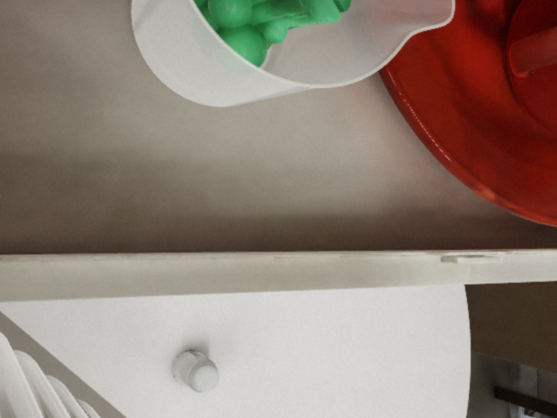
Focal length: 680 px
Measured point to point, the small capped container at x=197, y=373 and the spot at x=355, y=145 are 0.518 m apart.
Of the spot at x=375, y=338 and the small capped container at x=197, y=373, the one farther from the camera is the spot at x=375, y=338.
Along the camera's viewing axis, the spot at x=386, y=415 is 0.940 m out.
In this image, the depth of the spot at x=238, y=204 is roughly 0.275 m.
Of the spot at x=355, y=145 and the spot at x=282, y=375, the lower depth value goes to the spot at x=355, y=145.
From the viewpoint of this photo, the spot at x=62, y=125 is 0.247 m away.
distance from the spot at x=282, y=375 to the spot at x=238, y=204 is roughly 0.638 m
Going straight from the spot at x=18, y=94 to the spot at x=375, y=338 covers 0.764 m.
